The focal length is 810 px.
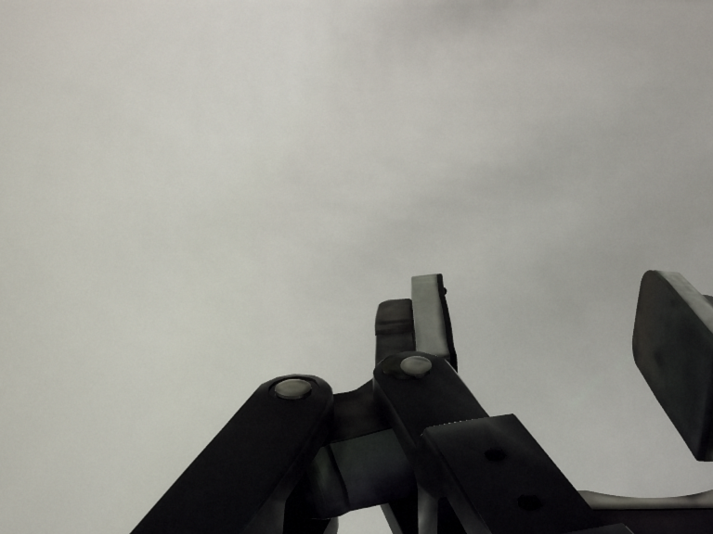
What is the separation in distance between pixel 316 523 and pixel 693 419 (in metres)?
0.068

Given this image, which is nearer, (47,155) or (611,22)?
(611,22)

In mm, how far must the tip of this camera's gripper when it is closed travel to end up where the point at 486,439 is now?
77

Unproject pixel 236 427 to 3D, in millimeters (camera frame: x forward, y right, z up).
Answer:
(110, -16, -22)

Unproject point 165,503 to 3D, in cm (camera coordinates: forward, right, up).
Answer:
(9.5, -2.2, -2.8)

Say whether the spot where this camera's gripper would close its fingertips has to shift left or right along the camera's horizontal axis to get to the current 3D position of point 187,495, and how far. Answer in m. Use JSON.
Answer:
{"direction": "left", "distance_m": 0.058}

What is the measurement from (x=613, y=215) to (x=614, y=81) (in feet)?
0.235

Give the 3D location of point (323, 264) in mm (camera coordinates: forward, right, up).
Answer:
(450, -18, 1)

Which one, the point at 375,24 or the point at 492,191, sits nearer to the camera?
the point at 375,24

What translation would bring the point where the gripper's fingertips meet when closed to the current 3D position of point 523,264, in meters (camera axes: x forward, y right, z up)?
(0.276, 0.054, 0.011)

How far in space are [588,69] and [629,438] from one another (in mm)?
222

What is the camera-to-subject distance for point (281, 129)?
423 mm

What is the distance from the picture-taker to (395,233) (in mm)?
441

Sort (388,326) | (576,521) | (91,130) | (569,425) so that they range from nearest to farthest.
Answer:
1. (576,521)
2. (388,326)
3. (91,130)
4. (569,425)

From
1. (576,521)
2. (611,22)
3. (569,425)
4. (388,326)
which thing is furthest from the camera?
(569,425)

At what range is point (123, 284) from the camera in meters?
0.458

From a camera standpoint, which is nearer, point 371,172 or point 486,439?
point 486,439

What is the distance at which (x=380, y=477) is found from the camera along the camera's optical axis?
0.394 ft

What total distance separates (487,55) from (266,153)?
0.124 metres

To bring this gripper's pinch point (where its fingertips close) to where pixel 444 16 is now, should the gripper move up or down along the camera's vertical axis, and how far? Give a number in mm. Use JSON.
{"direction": "up", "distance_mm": 134}

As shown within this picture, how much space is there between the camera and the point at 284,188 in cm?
43.5

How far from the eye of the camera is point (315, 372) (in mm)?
474

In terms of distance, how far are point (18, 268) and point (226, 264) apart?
117mm

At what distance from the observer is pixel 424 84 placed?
41.2 cm

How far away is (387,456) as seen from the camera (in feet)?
0.392

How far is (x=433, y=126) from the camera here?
1.376 feet

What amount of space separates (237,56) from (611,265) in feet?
0.753
